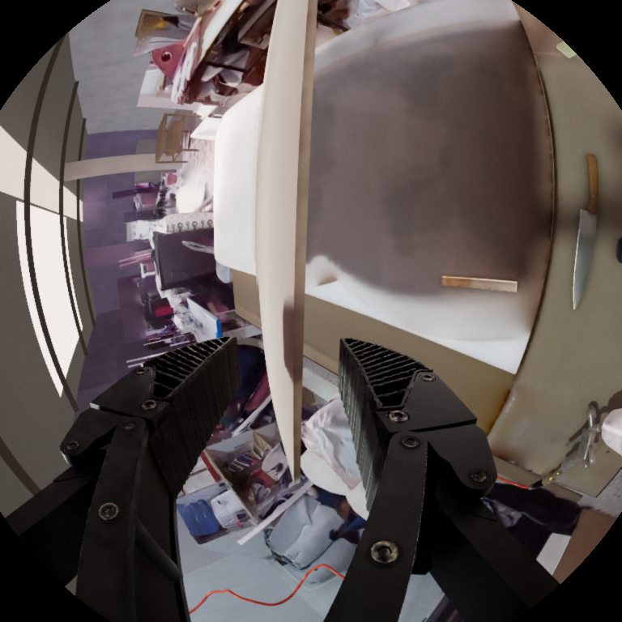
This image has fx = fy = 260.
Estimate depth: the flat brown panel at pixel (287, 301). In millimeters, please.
107 millimeters
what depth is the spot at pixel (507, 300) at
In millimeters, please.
384 millimeters
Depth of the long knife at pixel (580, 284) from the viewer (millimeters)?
283 millimeters
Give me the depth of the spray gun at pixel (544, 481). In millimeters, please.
331 millimeters
